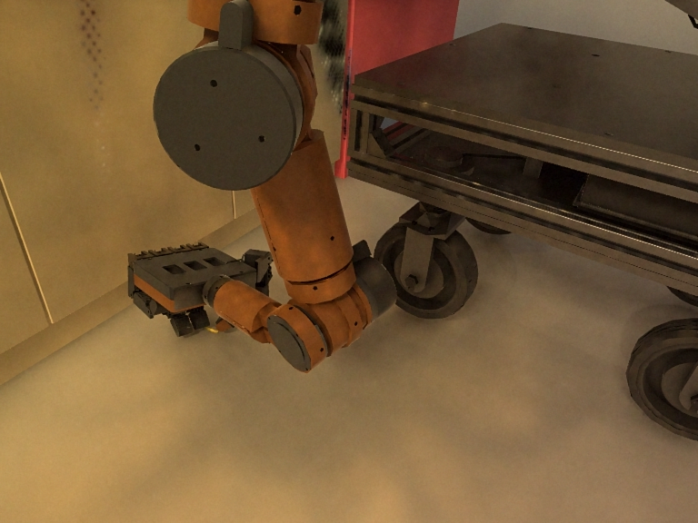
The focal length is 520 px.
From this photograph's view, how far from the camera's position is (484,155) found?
74.7 centimetres

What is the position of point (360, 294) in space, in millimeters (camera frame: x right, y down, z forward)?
(13, 37, 578)

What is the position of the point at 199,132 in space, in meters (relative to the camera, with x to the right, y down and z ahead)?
(-0.102, -0.088, 0.353)

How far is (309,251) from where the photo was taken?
51.2cm

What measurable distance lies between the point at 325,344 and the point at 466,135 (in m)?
0.284

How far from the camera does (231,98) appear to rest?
1.120 ft

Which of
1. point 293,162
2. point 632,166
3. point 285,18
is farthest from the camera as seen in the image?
point 632,166

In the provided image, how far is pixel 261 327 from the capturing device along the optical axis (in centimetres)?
60.0

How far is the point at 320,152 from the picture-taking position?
48.6 centimetres

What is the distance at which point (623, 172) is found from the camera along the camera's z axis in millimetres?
517

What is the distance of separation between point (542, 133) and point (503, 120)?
43 millimetres

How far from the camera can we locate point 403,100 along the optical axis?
0.614 meters

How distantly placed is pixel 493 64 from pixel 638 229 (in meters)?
0.315

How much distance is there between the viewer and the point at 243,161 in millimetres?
362

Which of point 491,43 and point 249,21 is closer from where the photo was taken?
point 249,21

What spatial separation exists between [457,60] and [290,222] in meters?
0.405

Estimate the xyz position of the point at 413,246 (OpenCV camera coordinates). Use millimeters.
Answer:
(98, -23, 780)

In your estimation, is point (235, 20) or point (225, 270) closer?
point (235, 20)

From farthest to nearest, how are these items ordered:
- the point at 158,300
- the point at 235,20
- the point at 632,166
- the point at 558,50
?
the point at 558,50, the point at 158,300, the point at 632,166, the point at 235,20

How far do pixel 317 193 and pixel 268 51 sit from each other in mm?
156

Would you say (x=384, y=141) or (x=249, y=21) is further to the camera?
(x=384, y=141)

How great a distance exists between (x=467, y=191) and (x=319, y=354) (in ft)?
0.862

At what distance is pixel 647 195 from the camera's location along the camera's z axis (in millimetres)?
545
